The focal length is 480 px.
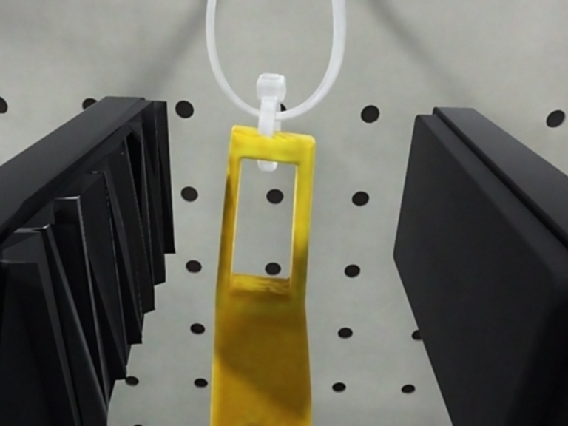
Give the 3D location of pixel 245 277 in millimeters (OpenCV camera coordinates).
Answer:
(-7, 12, 87)

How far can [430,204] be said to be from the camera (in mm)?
68

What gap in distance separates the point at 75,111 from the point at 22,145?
0.073ft

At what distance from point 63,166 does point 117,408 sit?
0.618ft

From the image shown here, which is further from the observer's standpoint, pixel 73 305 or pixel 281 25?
pixel 281 25

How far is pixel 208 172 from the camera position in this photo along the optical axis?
0.16 metres

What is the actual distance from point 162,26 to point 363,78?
2.40 inches

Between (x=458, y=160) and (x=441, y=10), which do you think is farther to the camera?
(x=441, y=10)

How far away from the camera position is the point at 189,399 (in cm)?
20.5

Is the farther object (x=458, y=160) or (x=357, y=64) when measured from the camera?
(x=357, y=64)

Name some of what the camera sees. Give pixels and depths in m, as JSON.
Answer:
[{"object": "paint roller", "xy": [242, 384], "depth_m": 0.091}]

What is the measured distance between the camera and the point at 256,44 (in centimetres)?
14.1

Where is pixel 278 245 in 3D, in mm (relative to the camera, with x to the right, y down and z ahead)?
(-2, 12, 171)

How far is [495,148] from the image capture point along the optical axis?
0.06 m

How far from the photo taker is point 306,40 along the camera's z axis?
5.54 inches

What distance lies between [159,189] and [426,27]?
102 millimetres

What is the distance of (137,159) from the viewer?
0.06 meters

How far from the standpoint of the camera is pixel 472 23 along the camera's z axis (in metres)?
0.14
